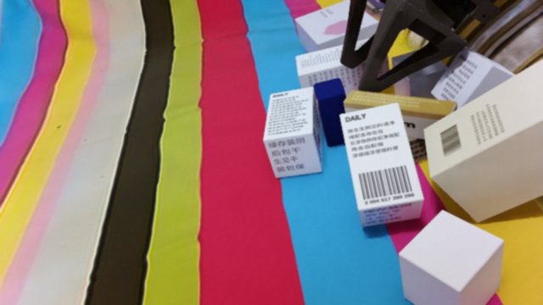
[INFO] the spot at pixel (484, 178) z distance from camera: 0.27 m
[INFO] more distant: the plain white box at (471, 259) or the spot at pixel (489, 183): the spot at pixel (489, 183)
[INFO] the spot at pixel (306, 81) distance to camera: 0.43 m
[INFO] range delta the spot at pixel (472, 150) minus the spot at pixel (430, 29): -0.06 m
